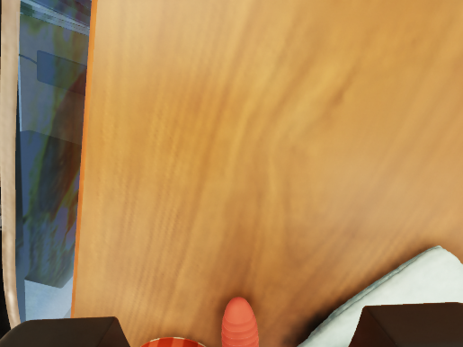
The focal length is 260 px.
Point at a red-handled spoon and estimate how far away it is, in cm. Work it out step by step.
Position in the image: (236, 310)
Edge pixels: (222, 330), (257, 328)
Size in the image = sqrt((257 - 222)^2 + (330 - 328)^2) = 35 px
True size: about 2.1 cm
Depth = focal length * true size / size in the image = 260 * 2.1 / 35 = 15.6 cm
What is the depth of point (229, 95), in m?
0.11
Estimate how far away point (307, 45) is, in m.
0.10
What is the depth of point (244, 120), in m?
0.12
